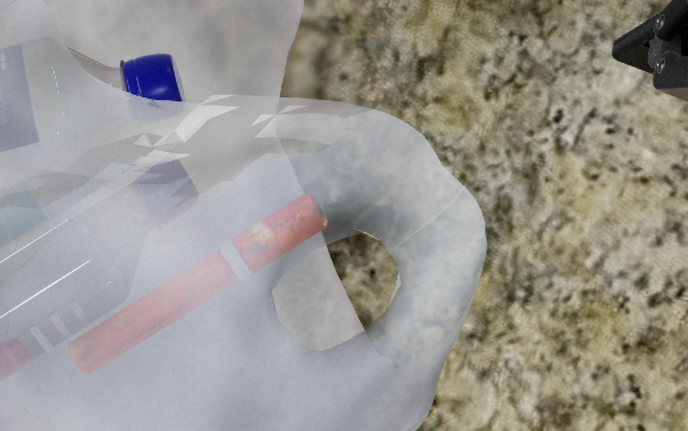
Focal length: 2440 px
Depth-wise, of point (683,36) and point (654,235), the nearer is point (683,36).
Measured from the camera, point (440,62) is 44.4 inches away.
Straight-line distance, point (450,368) to point (527,307): 1.7 inches.
Point (502,202) is at a depth of 43.3 inches.
The straight-line distance between point (683,36) and point (502,202) is 10.2 inches.
